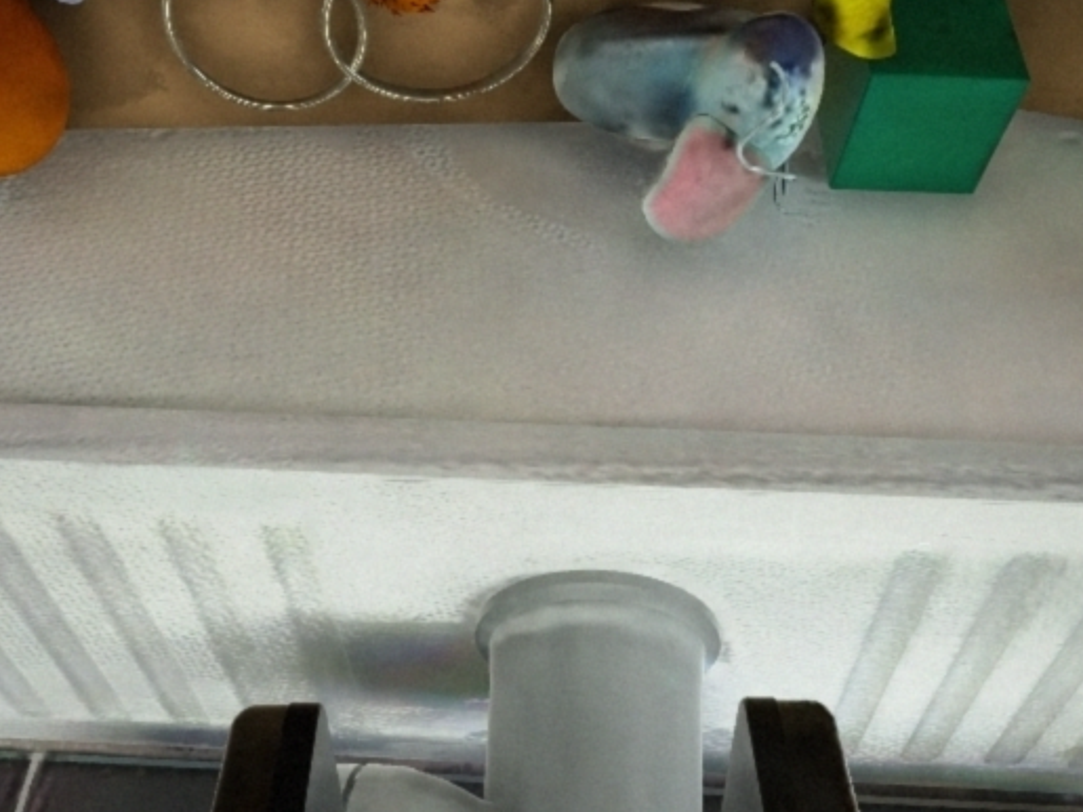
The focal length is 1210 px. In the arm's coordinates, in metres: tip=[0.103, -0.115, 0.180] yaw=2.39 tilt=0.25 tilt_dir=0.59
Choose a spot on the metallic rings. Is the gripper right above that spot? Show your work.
Metallic rings: pixel (459, 91)
Going straight down, the gripper lands: above the picture
Gap right in the picture ≈ -0.026 m
Gap up in the picture ≈ -0.053 m
Picture right, in the arm's axes = (cos(yaw), sin(yaw)) = (cos(2.39), sin(2.39)) = (-0.731, 0.683)
Picture up, in the arm's axes = (-sin(yaw), cos(yaw)) = (-0.683, -0.731)
Move = gap right × picture right + gap up × picture up = -0.026 × (-0.731, 0.683) + (-0.053) × (-0.683, -0.731) = (0.055, 0.021) m
Goal = tip + move = (0.103, -0.115) + (0.055, 0.021) = (0.158, -0.094) m
Distance to move = √(0.055² + 0.021²) = 0.059 m
Lined up (within 0.02 m)? 0.059 ≥ 0.02, so no
